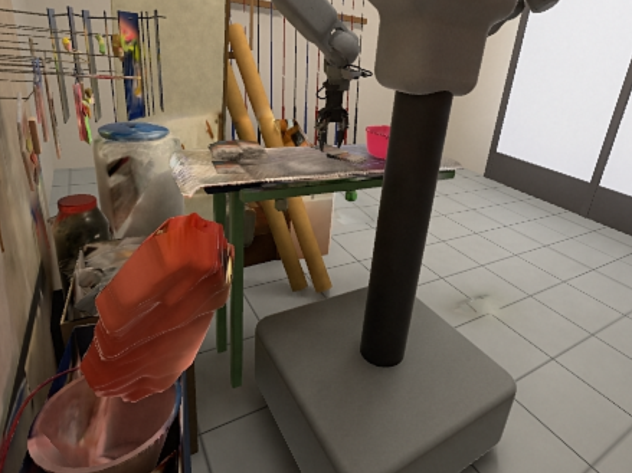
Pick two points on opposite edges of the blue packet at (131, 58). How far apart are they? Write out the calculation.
Physical size ≈ 22.4 cm
Opposite edges: (127, 11), (137, 119)
Size in pixels = √((137 − 127)² + (119 − 11)²) = 108 px
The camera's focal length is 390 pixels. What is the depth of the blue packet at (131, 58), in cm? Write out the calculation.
Distance = focal length × physical size ÷ size in pixels = 390 × 22.4 ÷ 108 = 80.9 cm
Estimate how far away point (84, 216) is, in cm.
107.7
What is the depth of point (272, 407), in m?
1.11
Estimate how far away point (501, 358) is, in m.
1.53
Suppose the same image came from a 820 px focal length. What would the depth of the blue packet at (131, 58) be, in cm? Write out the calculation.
Distance = focal length × physical size ÷ size in pixels = 820 × 22.4 ÷ 108 = 170.1 cm
